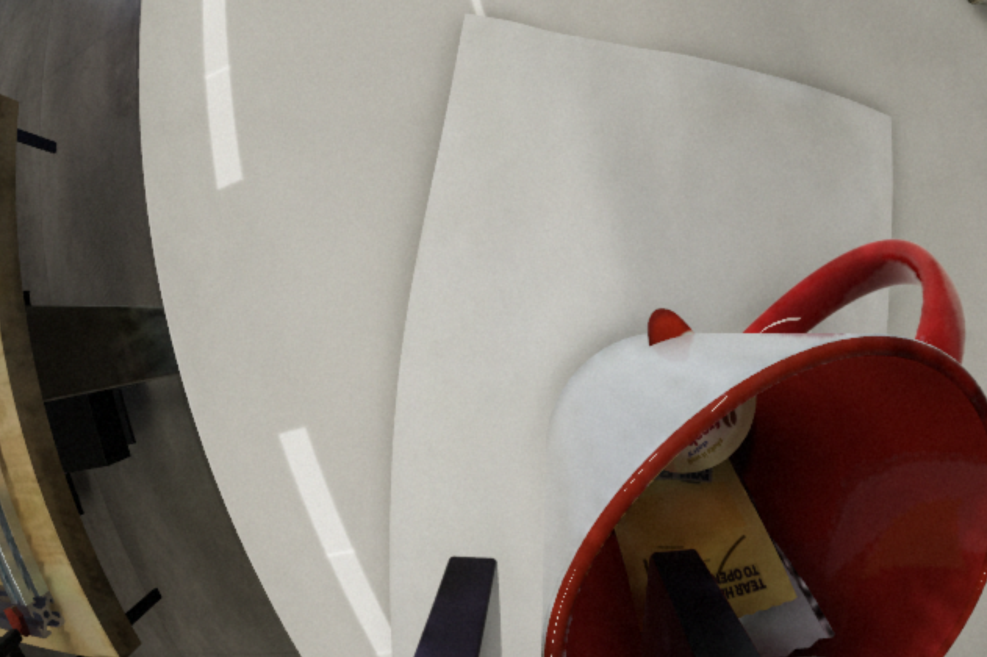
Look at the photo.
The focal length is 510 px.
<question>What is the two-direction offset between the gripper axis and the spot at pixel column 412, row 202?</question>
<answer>Left: 5 centimeters, up: 8 centimeters</answer>
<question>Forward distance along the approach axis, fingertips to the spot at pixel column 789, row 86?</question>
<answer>10 centimeters</answer>
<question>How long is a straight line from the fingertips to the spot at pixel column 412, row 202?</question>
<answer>14 centimeters</answer>
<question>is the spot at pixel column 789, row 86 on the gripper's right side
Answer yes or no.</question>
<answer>Yes</answer>
